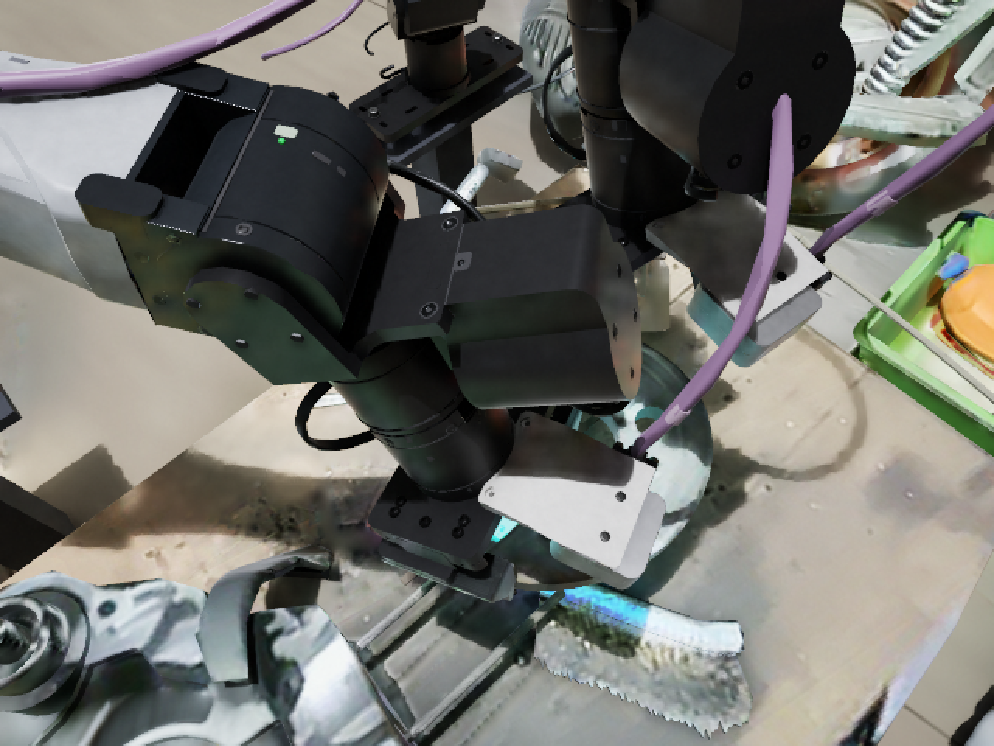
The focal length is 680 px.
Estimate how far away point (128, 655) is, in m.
0.381
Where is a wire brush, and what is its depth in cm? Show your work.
Location: (718, 684)
Edge pixels: (535, 629), (748, 686)
Size in the image = sqrt((748 - 535)^2 + (686 - 629)^2) = 220 px
Actual size: about 14.4 cm
Depth = focal length * actual size / size in the image = 680 * 14.4 / 220 = 44.5 cm
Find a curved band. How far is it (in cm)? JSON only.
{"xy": [219, 645], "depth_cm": 36.2}
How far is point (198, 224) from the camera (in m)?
0.186
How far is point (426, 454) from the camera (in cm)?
29.2
